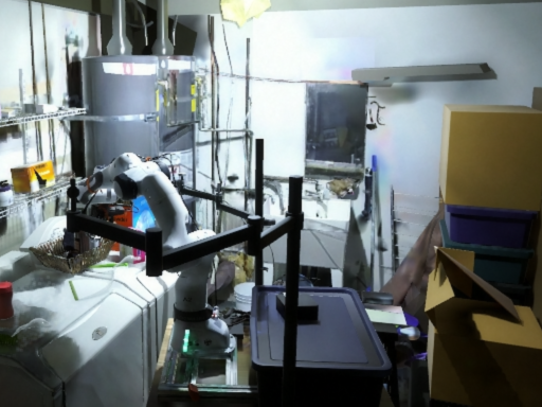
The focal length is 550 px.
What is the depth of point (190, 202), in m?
3.971
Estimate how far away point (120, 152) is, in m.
3.220
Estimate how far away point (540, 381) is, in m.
2.223
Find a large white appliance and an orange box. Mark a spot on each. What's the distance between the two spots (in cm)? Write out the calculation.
Large white appliance: pixel (111, 346), depth ≈ 204.2 cm
Orange box: pixel (36, 170), depth ≈ 261.6 cm
Offset across the image ≈ 77.9 cm
Depth offset = 261.6 - 204.2 = 57.4 cm
Straight-line distance = √(offset across the image² + depth offset²) = √(77.9² + 57.4²) = 96.8 cm
